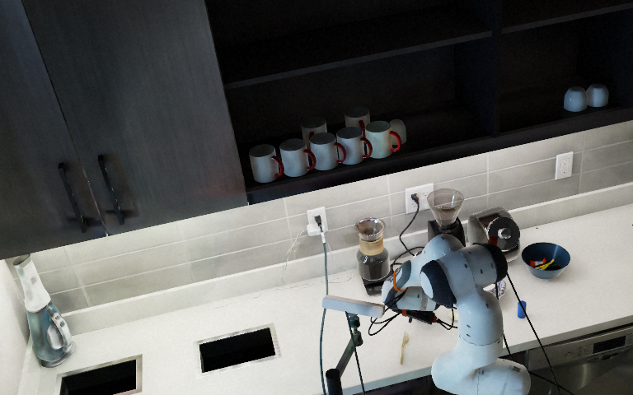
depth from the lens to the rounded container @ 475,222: 2.63 meters
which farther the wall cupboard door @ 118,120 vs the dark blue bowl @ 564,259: the dark blue bowl
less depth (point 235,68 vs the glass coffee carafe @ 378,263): point 235,68
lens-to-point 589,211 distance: 2.86 meters
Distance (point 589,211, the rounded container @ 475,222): 0.58 meters
